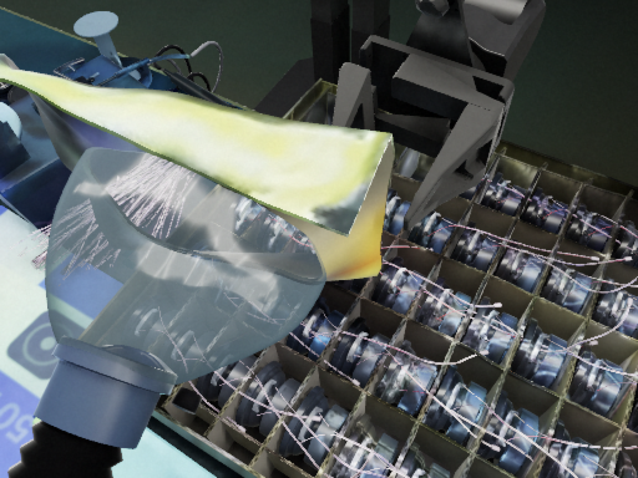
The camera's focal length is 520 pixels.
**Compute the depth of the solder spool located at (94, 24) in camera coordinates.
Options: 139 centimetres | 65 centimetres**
65 centimetres

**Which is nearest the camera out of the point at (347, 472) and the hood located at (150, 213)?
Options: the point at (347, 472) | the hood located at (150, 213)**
the hood located at (150, 213)

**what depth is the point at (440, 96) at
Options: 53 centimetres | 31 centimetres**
31 centimetres

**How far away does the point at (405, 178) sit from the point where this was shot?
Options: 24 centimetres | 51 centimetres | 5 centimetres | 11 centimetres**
51 centimetres

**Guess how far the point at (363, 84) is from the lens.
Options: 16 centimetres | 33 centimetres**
33 centimetres

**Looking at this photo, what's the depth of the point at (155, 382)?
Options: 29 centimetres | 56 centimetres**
29 centimetres

